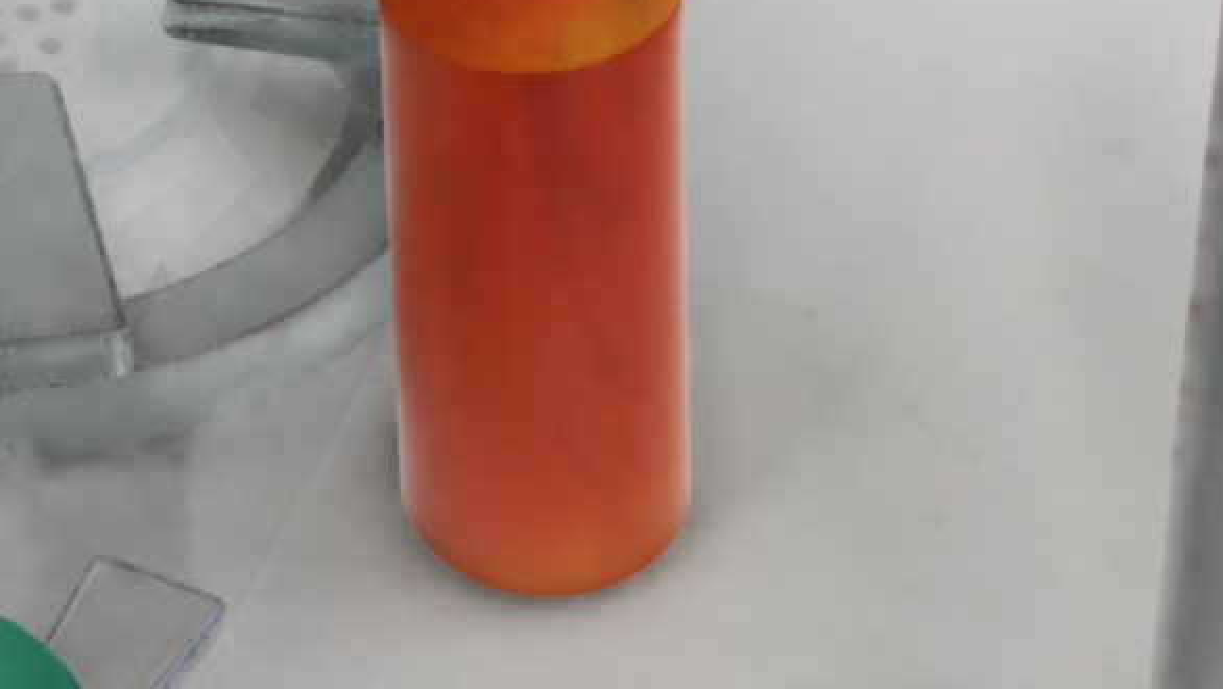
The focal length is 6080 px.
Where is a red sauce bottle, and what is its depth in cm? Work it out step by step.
Pixel: (510, 318)
Opposite edges: (392, 304), (686, 292)
Apparent span = sqrt((686 - 392)^2 + (304 - 292)^2) = 294 px
True span: about 3.4 cm
Distance from the camera = focal length * true span / apparent span = 6080 * 3.4 / 294 = 70.3 cm
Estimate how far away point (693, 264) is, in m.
0.77
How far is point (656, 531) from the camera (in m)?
0.73
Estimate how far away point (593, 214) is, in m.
0.69
